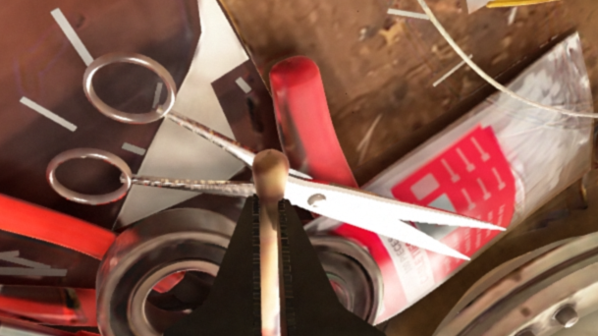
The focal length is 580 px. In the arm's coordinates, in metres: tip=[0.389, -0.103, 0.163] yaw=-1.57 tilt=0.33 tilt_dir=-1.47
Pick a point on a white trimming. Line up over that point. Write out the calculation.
White trimming: at (68, 28)
Spot straight below the gripper: (172, 14)
Offset right in the image ≈ -0.031 m
Offset up in the image ≈ 0.001 m
Image right, in the arm's axes = (cos(yaw), sin(yaw)) = (cos(-1.57), sin(-1.57)) = (0.001, -1.000)
Image up, in the arm's axes = (-sin(yaw), cos(yaw)) = (1.000, 0.001)
Move = offset right · image right + offset up · image up = -0.031 · (0.001, -1.000) + 0.001 · (1.000, 0.001) = (0.001, 0.031) m
Target = tip + move = (0.389, -0.103) + (0.001, 0.031) = (0.390, -0.072) m
Length of the move = √(0.001² + 0.031²) = 0.031 m
Already lined up (within 0.02 m)? 0.031 ≥ 0.02, so no
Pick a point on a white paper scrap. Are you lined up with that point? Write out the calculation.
White paper scrap: at (190, 102)
Spot straight below the gripper: (172, 14)
Offset right in the image ≈ 0.003 m
Offset up in the image ≈ -0.031 m
Image right, in the arm's axes = (cos(yaw), sin(yaw)) = (cos(-1.57), sin(-1.57)) = (0.001, -1.000)
Image up, in the arm's axes = (-sin(yaw), cos(yaw)) = (1.000, 0.001)
Move = offset right · image right + offset up · image up = 0.003 · (0.001, -1.000) + (-0.031) · (1.000, 0.001) = (-0.031, -0.003) m
Target = tip + move = (0.389, -0.103) + (-0.031, -0.003) = (0.358, -0.106) m
Length of the move = √((-0.031)² + (-0.003)²) = 0.031 m
Lined up (within 0.02 m)? 0.031 ≥ 0.02, so no
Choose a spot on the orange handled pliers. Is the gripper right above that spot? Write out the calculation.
Orange handled pliers: at (33, 217)
Spot straight below the gripper: (172, 14)
Offset right in the image ≈ -0.054 m
Offset up in the image ≈ -0.058 m
Image right, in the arm's axes = (cos(yaw), sin(yaw)) = (cos(-1.57), sin(-1.57)) = (0.001, -1.000)
Image up, in the arm's axes = (-sin(yaw), cos(yaw)) = (1.000, 0.001)
Move = offset right · image right + offset up · image up = -0.054 · (0.001, -1.000) + (-0.058) · (1.000, 0.001) = (-0.058, 0.054) m
Target = tip + move = (0.389, -0.103) + (-0.058, 0.054) = (0.331, -0.049) m
Length of the move = √((-0.058)² + 0.054²) = 0.079 m
Lined up (within 0.02 m)? 0.079 ≥ 0.02, so no
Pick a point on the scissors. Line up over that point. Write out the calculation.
Scissors: at (306, 187)
Spot straight below the gripper: (172, 14)
Offset right in the image ≈ 0.039 m
Offset up in the image ≈ -0.063 m
Image right, in the arm's axes = (cos(yaw), sin(yaw)) = (cos(-1.57), sin(-1.57)) = (0.001, -1.000)
Image up, in the arm's axes = (-sin(yaw), cos(yaw)) = (1.000, 0.001)
Move = offset right · image right + offset up · image up = 0.039 · (0.001, -1.000) + (-0.063) · (1.000, 0.001) = (-0.063, -0.039) m
Target = tip + move = (0.389, -0.103) + (-0.063, -0.039) = (0.326, -0.142) m
Length of the move = √((-0.063)² + (-0.039)²) = 0.074 m
Already lined up (within 0.02 m)? 0.074 ≥ 0.02, so no
